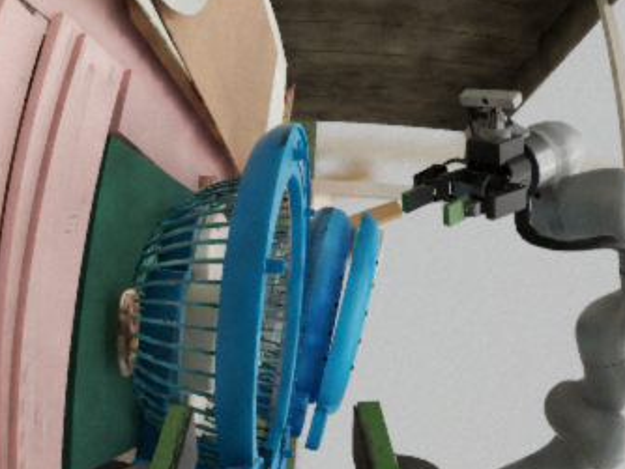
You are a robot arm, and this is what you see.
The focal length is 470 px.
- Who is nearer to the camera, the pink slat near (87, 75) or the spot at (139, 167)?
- the pink slat near (87, 75)
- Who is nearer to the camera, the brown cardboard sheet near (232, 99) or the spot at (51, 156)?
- the spot at (51, 156)
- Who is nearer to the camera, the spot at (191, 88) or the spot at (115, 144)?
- the spot at (115, 144)
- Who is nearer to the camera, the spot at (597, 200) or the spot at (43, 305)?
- the spot at (43, 305)
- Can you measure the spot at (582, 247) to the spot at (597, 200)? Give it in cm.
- roughly 9.2 cm
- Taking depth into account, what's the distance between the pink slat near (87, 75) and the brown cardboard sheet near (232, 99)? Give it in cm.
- roughly 23.7 cm
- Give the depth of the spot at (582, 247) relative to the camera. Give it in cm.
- roughly 49.4 cm
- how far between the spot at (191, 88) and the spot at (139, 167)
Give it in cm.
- roughly 10.2 cm
